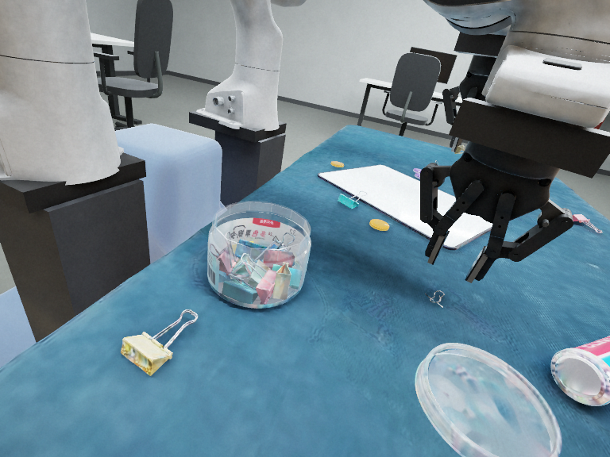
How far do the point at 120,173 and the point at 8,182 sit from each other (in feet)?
0.409

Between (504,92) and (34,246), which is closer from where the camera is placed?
(504,92)

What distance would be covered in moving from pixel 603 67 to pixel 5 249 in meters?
0.706

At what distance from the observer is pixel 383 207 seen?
0.554 m

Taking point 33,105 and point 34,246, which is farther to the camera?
point 34,246

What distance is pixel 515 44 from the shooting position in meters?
0.232

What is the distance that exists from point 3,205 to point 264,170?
545mm

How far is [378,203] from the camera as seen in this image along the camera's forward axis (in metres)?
0.566

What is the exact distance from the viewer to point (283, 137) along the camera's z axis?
910 mm

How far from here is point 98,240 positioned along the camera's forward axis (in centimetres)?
46.3

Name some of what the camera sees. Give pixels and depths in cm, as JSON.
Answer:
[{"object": "yellow binder clip", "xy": [156, 357], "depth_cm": 22.8}]

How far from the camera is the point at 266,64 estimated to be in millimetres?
752

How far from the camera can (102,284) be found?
1.625ft

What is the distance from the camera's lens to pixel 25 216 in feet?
1.350

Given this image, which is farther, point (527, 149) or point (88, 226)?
point (88, 226)

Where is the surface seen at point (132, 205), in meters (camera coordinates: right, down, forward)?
(-0.270, -0.035, 0.497)

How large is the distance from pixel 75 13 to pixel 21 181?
0.671 ft

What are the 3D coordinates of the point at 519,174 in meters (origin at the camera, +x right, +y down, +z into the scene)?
(0.172, -0.044, 0.254)
